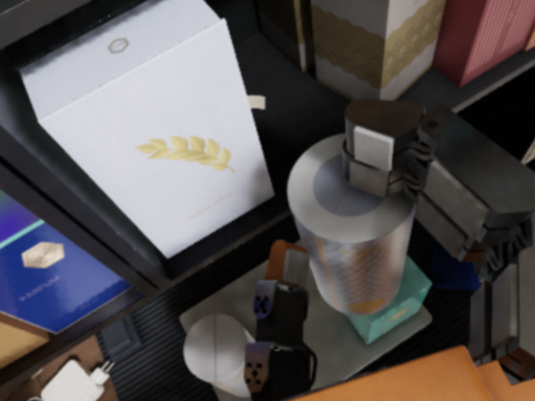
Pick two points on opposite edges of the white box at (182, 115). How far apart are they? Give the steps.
Physical size ~ 12.6 cm
Opposite edges: (82, 169), (243, 83)
Size in pixels = sqrt((243 - 82)**2 + (169 - 83)**2) = 183 px
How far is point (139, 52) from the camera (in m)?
0.255
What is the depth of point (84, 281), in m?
0.365
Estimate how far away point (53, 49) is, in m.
0.275
